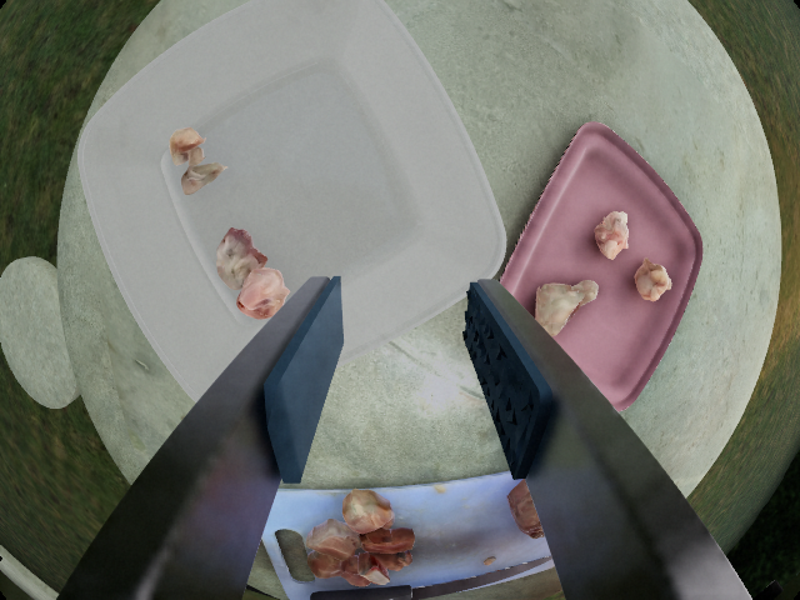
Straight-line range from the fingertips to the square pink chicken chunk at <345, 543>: 22.8 cm.
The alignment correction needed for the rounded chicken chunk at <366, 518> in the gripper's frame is 2.4 cm left and 17.6 cm down.
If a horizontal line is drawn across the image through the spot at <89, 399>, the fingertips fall above it.
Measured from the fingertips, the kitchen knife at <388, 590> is 32.0 cm away.
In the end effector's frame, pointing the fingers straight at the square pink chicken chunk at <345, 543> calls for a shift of 4.4 cm left and 21.8 cm down.
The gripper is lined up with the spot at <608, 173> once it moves 14.5 cm right and 5.2 cm up.
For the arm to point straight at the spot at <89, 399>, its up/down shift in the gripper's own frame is 10.4 cm down.
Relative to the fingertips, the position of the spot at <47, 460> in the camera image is lower.
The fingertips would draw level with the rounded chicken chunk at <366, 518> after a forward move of 5.2 cm.
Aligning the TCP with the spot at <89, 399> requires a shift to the left.
